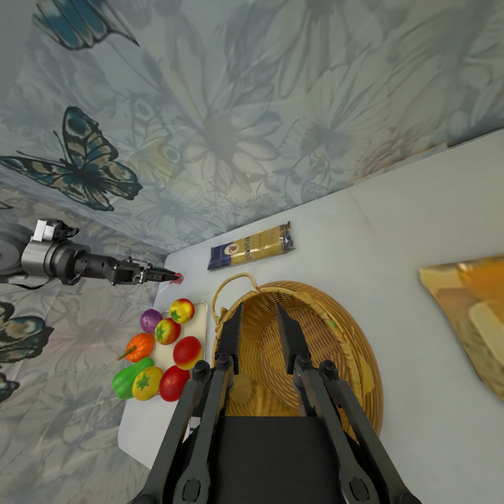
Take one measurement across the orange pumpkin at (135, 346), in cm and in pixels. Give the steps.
True span ≈ 8.0 cm
Endpoints: (128, 342), (148, 356)
Apparent span = sqrt((148 - 128)^2 + (356 - 342)^2) = 24 px
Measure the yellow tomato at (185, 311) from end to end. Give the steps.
True span ≈ 6.7 cm
Endpoints: (170, 311), (194, 311)
Apparent span = 194 - 170 = 24 px
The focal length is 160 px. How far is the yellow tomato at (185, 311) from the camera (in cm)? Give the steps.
Distance from the camera = focal length * true span / apparent span = 160 * 6.7 / 24 = 44.7 cm
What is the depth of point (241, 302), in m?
0.154
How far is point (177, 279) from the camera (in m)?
0.383
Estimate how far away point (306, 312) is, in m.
0.333
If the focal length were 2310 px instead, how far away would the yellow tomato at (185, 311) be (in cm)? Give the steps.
Distance from the camera = focal length * true span / apparent span = 2310 * 6.7 / 24 = 644.9 cm
